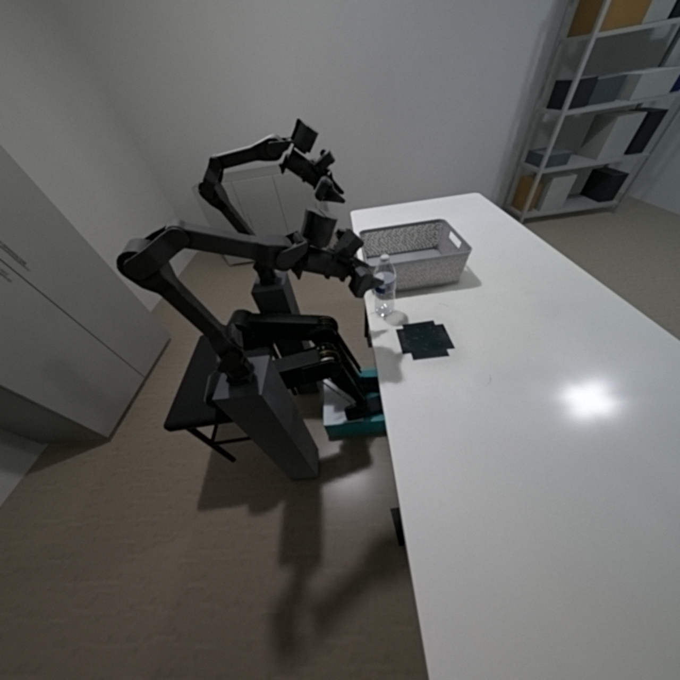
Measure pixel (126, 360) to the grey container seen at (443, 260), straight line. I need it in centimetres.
206.4 centimeters.
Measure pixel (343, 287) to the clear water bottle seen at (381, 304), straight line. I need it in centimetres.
164.9 centimeters.
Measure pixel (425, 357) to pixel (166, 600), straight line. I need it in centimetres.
143.5 centimeters.
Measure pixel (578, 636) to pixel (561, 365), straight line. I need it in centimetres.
49.6 centimeters.
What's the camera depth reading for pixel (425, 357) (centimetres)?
68.1 centimeters.
